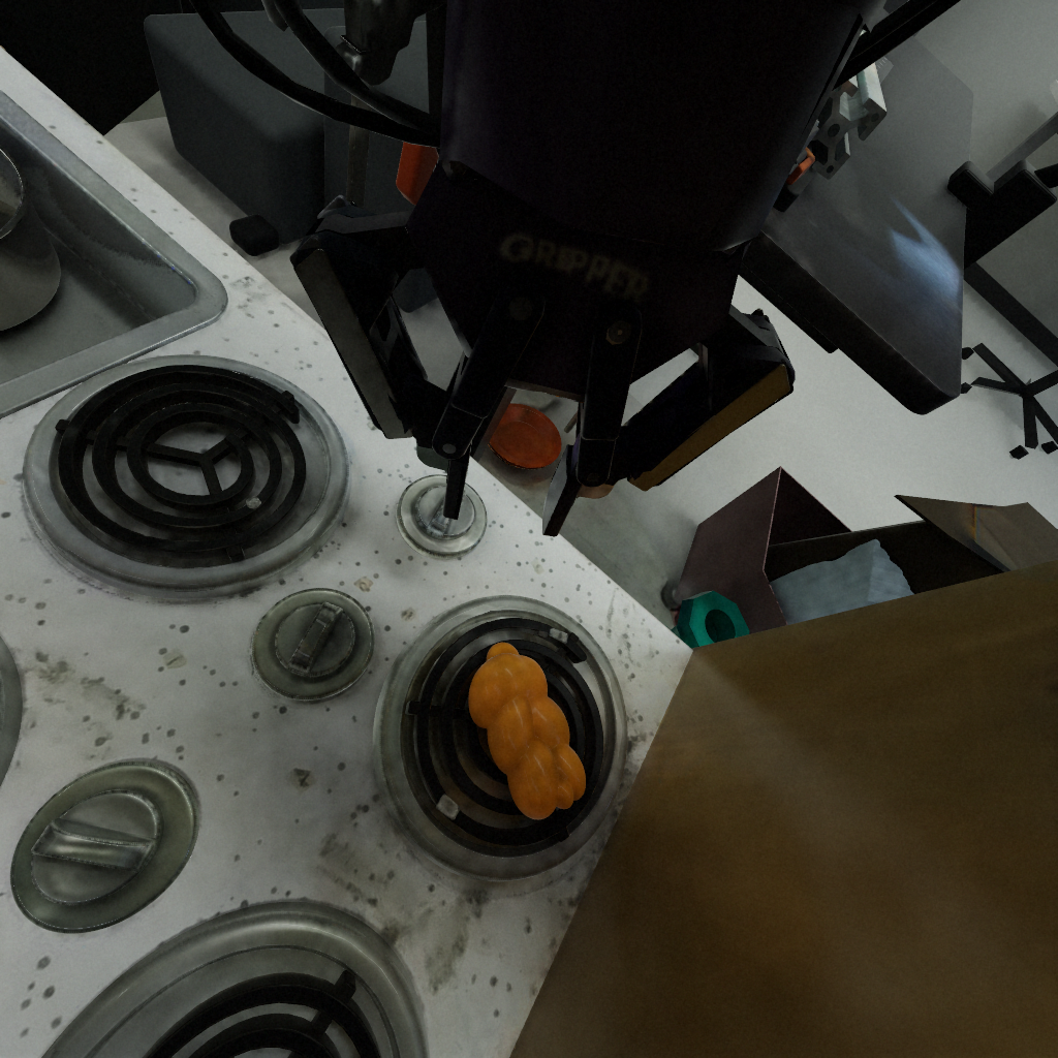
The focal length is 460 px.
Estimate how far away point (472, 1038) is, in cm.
18.7
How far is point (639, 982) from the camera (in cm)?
16.6
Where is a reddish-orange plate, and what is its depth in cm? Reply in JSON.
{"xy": [524, 423], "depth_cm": 104.6}
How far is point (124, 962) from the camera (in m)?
0.161
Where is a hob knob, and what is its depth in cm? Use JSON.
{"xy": [68, 848], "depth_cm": 15.2}
